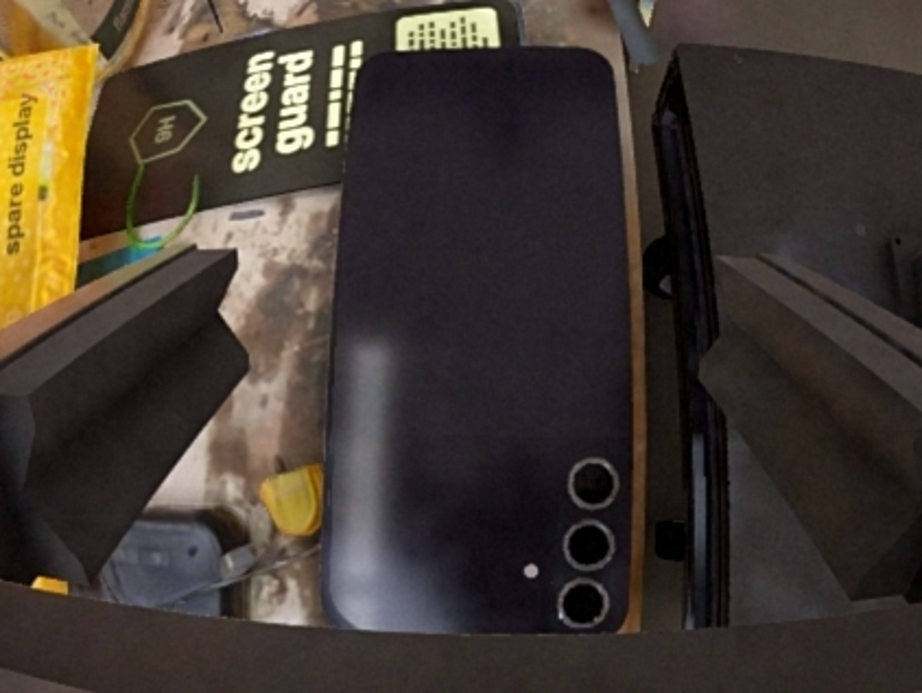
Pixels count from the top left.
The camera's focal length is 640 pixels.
In the left-right direction, the dark phone at column 532, row 353 is displaced from the claw by 1.3 cm to the right.
The approach-axis offset between the TCP and the dark phone at column 532, row 353 is 3.2 cm.
To line the gripper up with the dark phone at column 532, row 353 in its own frame, it must move 2.4 cm down.
The TCP must translate sideways to align with the surface at column 569, row 291, by 2.2 cm to the right.
